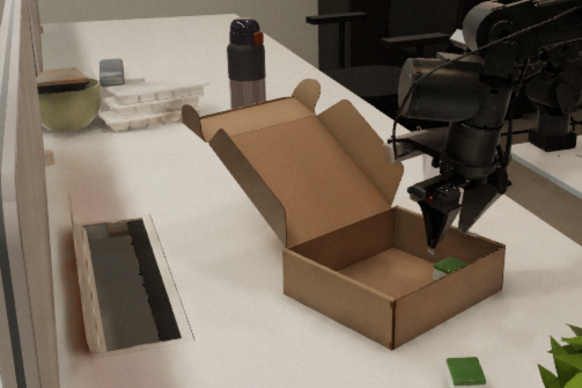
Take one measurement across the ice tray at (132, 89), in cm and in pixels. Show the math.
True size ≈ 19.9 cm
Edge pixels: (113, 96), (209, 83)
Apparent size = √((209 − 113)² + (96 − 83)²) = 97 px
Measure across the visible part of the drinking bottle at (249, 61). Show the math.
True size ≈ 7.4 cm
Edge pixels: (228, 63), (264, 61)
Apparent size = √((264 − 228)² + (63 − 61)²) = 36 px
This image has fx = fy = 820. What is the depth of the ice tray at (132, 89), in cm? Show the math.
Distance from the camera = focal length × true size / apparent size = 820 × 19.9 / 97 = 168.2 cm
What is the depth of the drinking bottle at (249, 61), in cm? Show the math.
Distance from the camera = focal length × true size / apparent size = 820 × 7.4 / 36 = 168.6 cm
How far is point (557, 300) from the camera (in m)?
1.003
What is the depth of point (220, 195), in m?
1.332
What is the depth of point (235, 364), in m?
0.869
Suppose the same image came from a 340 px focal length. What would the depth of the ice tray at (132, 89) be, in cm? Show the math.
Distance from the camera = focal length × true size / apparent size = 340 × 19.9 / 97 = 69.8 cm
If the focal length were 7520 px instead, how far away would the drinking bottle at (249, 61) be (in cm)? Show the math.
Distance from the camera = focal length × true size / apparent size = 7520 × 7.4 / 36 = 1545.8 cm
